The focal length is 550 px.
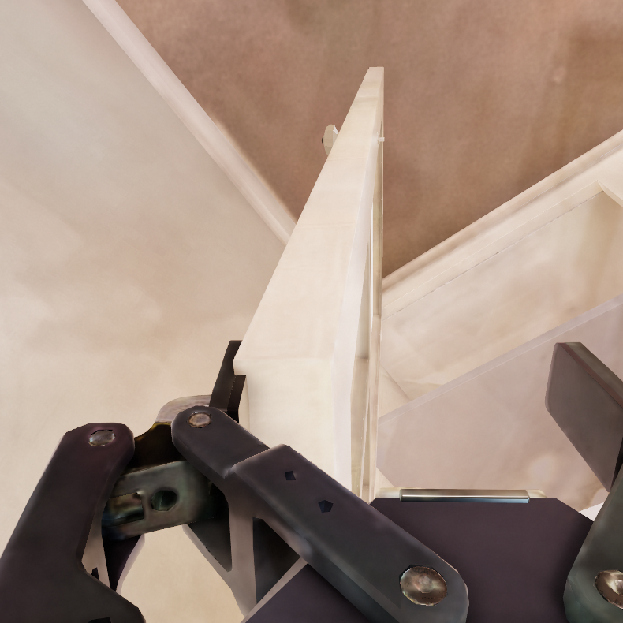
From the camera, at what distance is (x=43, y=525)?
0.284 ft

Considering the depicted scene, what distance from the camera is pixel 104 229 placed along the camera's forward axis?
0.65m

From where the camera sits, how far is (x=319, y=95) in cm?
101.4

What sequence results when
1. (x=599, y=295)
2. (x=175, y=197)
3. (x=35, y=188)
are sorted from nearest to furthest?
(x=35, y=188)
(x=175, y=197)
(x=599, y=295)

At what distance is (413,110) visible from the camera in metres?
1.00

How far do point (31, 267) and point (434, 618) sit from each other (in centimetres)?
54.8

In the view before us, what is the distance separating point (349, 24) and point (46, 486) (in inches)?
40.09

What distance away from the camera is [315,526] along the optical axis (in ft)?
0.27

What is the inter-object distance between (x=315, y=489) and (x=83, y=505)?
0.124ft

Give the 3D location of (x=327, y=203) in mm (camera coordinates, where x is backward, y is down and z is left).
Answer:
(-244, -49, -7)

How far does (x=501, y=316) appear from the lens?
108.2cm

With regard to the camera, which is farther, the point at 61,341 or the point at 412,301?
the point at 412,301

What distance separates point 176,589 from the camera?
48.2cm

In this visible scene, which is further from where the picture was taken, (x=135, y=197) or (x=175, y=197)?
(x=175, y=197)

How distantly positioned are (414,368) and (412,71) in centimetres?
58.8

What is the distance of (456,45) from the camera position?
0.94 metres

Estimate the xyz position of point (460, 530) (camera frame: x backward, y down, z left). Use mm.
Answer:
(-90, 35, -24)

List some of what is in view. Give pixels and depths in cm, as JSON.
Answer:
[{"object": "cabinet door", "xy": [334, 369], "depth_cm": 13.8}]
